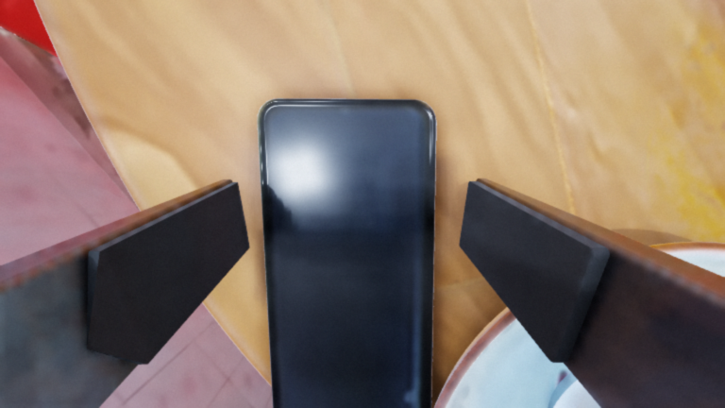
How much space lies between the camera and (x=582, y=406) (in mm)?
91

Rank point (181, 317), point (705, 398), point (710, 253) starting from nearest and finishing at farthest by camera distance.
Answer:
point (705, 398), point (181, 317), point (710, 253)

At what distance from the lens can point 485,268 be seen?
78mm

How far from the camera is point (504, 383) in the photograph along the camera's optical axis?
12.2 centimetres

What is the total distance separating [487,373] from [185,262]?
142 millimetres

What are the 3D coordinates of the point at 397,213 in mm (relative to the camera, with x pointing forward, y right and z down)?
(109, 16, 5)

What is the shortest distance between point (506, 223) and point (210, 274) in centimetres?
8.9

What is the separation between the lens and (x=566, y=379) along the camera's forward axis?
0.397 ft

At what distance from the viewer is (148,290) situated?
0.169ft

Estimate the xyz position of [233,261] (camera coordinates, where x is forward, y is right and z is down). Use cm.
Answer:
(8.6, -4.7, 2.1)

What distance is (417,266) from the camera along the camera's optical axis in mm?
112

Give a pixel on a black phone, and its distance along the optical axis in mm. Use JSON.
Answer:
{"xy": [326, 298], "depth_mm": 113}

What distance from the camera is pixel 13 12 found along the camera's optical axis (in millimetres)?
572

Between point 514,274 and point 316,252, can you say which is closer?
point 514,274

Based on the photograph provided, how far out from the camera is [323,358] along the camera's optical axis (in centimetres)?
11.6

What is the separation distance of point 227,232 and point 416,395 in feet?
0.392

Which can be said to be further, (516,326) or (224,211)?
(516,326)
